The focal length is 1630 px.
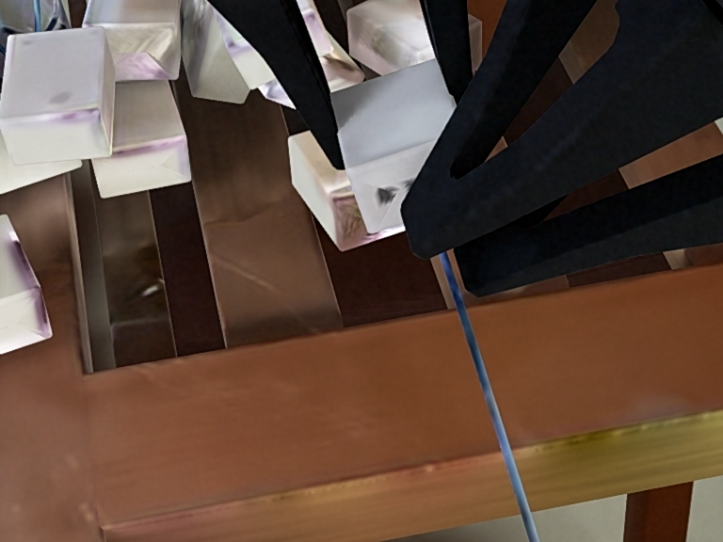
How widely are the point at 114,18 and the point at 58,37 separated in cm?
2.7

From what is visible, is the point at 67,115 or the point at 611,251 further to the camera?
the point at 67,115

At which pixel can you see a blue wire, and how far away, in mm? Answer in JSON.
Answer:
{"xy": [486, 382], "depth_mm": 281}

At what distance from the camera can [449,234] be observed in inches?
11.49

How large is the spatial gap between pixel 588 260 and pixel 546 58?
0.124ft

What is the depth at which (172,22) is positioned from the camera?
0.443m

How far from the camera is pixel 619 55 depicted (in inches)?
10.14

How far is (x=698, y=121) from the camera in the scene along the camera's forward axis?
259mm

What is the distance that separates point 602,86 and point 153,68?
212mm

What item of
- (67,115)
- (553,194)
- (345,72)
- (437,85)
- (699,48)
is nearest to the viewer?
(699,48)

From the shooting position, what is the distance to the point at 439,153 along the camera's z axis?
30.3 centimetres

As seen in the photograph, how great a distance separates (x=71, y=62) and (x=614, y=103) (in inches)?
7.69

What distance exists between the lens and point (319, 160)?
1.381ft

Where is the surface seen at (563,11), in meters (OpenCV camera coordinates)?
(0.037, -0.047, 0.295)

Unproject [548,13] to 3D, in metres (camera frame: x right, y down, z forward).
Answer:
(0.034, -0.046, 0.294)

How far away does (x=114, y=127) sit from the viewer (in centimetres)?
43.6

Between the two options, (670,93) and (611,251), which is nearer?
(670,93)

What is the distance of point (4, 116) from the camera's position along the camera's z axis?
0.403 metres
